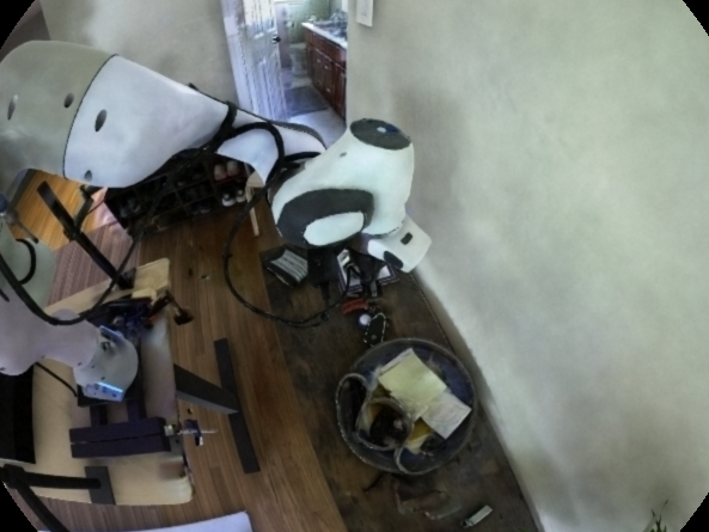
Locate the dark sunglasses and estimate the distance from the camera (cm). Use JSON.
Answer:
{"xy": [379, 420], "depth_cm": 50.3}

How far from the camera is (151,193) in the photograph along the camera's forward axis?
1.51m

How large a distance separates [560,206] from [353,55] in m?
0.67

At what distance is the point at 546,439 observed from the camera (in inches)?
13.72

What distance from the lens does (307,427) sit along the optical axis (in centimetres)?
50.9

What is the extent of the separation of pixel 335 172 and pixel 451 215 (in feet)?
0.93

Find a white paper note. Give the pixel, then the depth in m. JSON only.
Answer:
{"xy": [452, 408], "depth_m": 0.503}

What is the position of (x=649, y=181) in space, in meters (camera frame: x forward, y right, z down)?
(0.146, 0.255, -0.073)

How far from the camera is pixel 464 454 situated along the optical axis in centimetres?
47.0

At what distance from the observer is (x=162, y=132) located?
0.17 m

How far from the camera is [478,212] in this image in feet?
1.36

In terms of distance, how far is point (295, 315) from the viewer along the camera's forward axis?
0.65 m

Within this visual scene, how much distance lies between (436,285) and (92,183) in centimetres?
62.5

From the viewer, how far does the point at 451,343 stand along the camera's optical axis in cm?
63.5

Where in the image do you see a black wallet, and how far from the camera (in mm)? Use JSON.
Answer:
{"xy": [293, 270], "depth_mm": 681}

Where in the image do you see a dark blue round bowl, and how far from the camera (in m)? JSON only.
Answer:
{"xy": [454, 370], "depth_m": 0.546}

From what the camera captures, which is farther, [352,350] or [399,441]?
[352,350]

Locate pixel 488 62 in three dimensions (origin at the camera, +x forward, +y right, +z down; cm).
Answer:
(27.4, 16.9, -25.9)

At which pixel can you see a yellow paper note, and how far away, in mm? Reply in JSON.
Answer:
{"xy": [417, 380], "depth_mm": 533}

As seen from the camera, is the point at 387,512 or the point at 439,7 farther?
the point at 387,512

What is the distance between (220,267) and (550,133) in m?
1.73

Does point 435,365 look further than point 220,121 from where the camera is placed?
Yes
